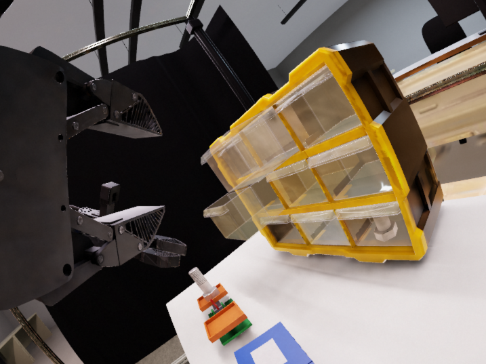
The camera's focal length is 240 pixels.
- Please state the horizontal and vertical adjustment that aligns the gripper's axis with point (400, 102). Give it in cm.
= right: 29.4, up: 11.0
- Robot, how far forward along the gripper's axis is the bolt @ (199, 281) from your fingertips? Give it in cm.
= 27.6
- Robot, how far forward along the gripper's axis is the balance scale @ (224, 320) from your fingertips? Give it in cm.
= 15.6
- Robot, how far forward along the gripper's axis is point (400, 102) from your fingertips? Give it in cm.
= 13.0
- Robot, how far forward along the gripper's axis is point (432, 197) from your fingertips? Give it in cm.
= 13.6
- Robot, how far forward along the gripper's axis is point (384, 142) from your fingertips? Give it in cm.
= 6.8
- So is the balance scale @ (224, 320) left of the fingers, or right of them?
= right
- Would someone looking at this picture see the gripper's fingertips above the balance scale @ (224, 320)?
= yes
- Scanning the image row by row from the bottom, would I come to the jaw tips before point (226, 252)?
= no
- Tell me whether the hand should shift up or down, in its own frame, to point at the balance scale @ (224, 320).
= down
